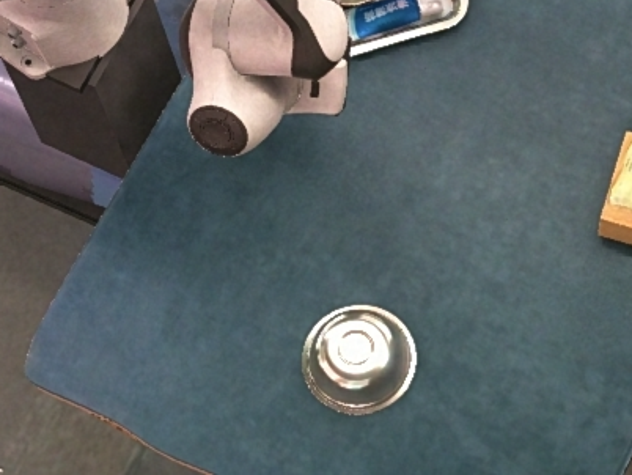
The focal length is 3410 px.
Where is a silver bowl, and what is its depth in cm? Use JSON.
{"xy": [340, 346], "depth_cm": 387.6}
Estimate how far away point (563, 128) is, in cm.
401.0
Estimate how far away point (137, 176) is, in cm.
401.4
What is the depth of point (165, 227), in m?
3.988
